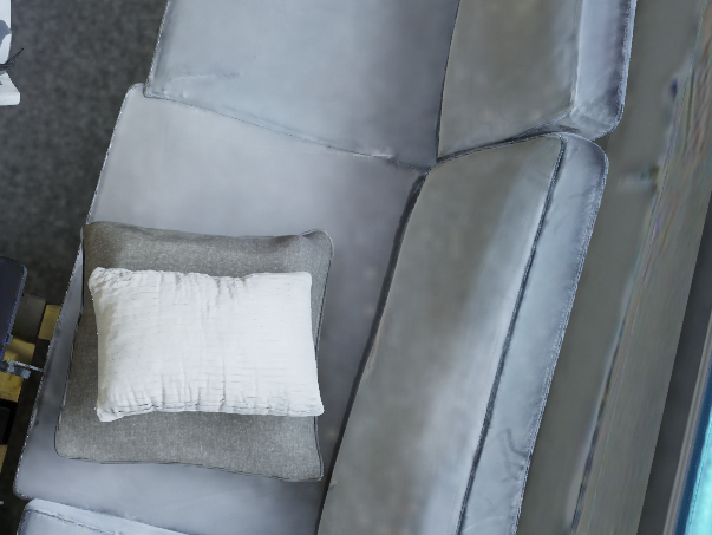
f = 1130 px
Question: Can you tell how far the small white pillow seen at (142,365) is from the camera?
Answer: 1.96 metres

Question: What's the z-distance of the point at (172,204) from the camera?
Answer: 2.33 metres

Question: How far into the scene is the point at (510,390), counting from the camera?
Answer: 1.95 metres

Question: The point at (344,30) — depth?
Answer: 2.46 metres

